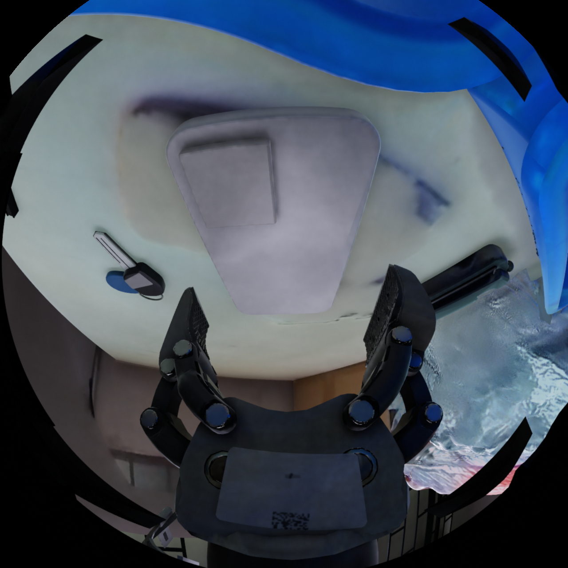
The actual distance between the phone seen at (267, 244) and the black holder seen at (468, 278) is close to 0.158 m.
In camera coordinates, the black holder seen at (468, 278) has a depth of 0.148 m.
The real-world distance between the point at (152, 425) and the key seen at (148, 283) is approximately 0.117 m.
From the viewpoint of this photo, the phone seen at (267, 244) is 0.122 m away.
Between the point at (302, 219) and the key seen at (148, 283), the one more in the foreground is the point at (302, 219).
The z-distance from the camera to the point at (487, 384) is 0.172 m.
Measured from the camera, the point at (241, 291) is 0.168 m away.
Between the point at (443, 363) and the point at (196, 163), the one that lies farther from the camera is the point at (443, 363).
